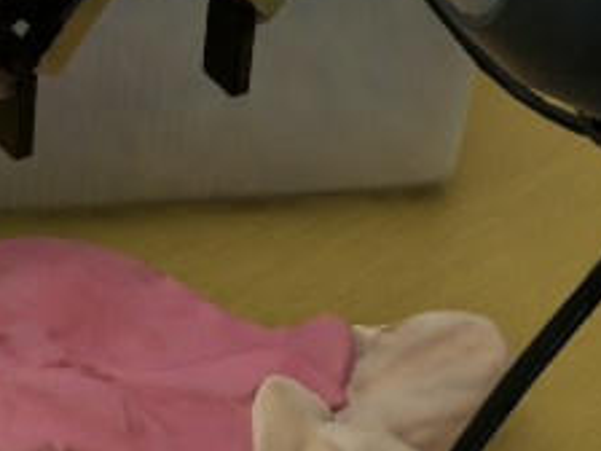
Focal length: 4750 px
depth to the surface at 189,264: 6.2 ft
the surface at 591,446 depth from viewpoint: 6.0 ft
the surface at 60,197 range from camera: 6.3 ft
camera depth of the surface at 95,390: 5.6 ft
lens-to-surface at 419,369 distance: 5.9 ft
